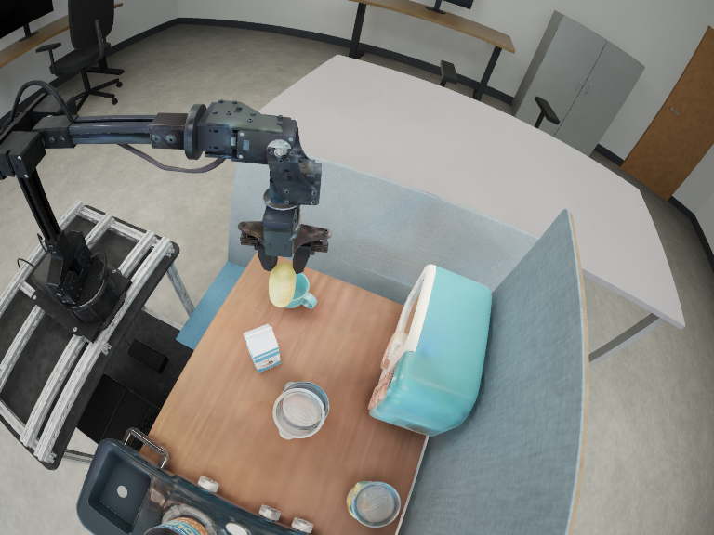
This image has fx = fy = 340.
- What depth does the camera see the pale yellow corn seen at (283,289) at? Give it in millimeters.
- 388 mm.
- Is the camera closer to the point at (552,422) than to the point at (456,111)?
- Yes.
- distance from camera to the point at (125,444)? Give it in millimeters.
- 355 mm.
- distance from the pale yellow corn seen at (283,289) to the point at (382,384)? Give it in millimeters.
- 183 mm.
